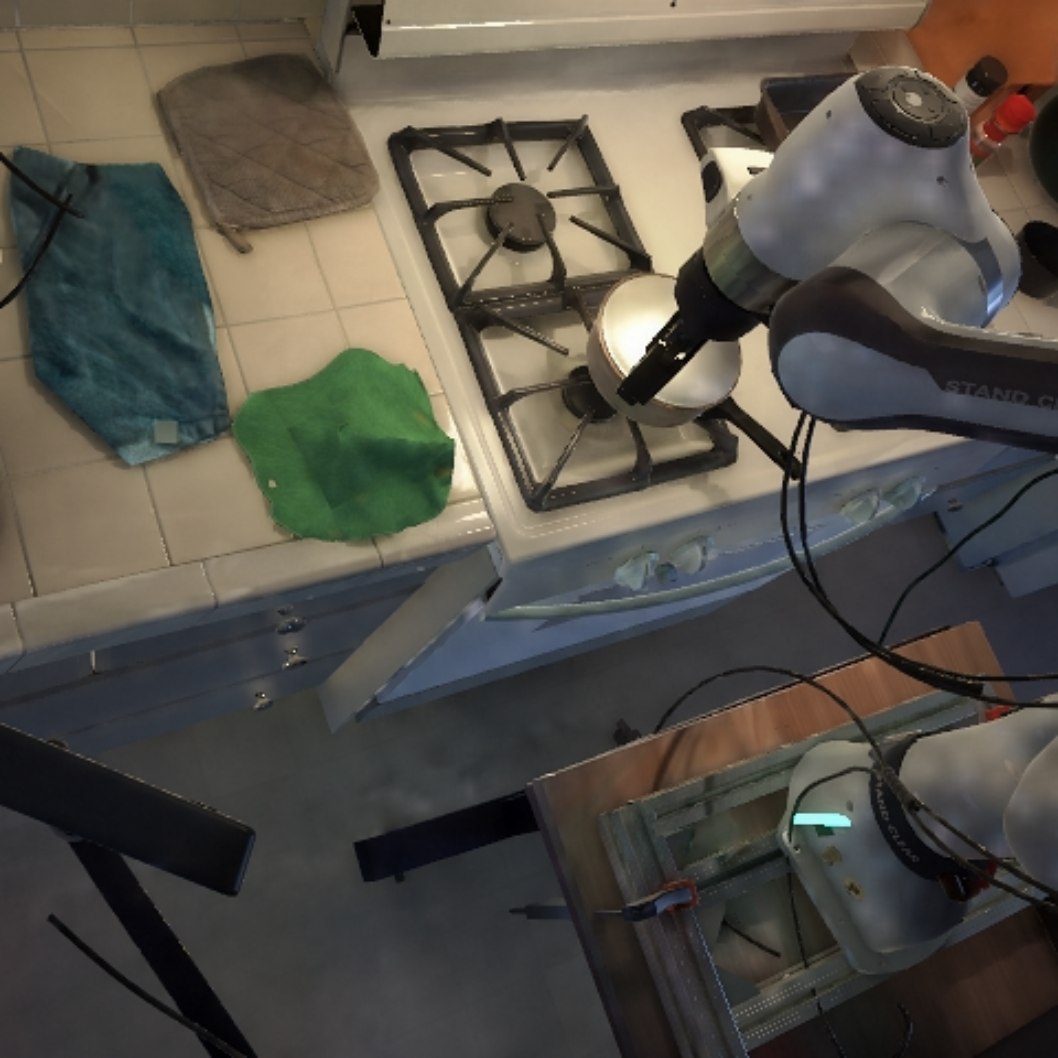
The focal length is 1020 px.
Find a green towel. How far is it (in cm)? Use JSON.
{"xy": [347, 470], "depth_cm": 93.4}
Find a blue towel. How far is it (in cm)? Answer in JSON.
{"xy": [150, 386], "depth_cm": 91.2}
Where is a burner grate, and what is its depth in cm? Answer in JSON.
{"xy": [530, 309], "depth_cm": 109.9}
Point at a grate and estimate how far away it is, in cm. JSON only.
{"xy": [589, 148], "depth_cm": 121.2}
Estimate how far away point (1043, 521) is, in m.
2.124
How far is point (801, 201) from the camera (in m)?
0.650
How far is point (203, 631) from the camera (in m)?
1.007
